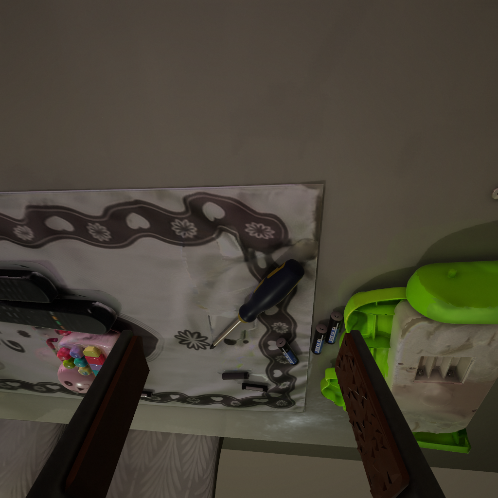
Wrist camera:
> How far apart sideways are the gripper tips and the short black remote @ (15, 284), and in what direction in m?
left 0.276 meters
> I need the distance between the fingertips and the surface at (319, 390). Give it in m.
0.396 meters
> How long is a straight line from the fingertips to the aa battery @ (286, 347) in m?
0.251 meters
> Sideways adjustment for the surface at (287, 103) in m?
right 0.031 meters
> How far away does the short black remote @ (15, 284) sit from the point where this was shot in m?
0.312 meters
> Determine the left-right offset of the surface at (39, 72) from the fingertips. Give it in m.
left 0.148 meters
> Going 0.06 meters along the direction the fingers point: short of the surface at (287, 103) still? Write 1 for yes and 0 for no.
1
